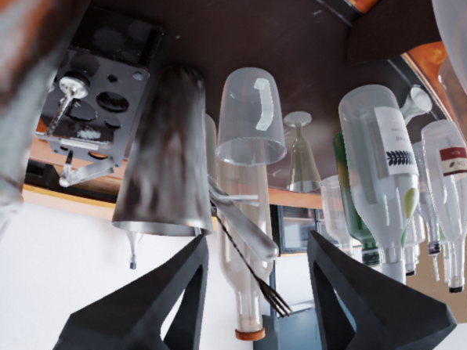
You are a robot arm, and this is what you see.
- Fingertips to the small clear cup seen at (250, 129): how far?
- 120 millimetres
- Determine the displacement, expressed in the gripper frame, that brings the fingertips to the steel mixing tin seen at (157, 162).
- 78 millimetres left, 7 millimetres up, 78 millimetres forward
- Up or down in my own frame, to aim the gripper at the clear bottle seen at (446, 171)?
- Down
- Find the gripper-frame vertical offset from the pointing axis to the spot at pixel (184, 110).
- 38 millimetres up
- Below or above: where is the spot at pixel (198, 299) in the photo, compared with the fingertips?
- Below
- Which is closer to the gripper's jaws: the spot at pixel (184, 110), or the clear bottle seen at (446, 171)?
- The spot at pixel (184, 110)
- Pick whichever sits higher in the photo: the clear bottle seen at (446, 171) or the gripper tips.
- The clear bottle seen at (446, 171)
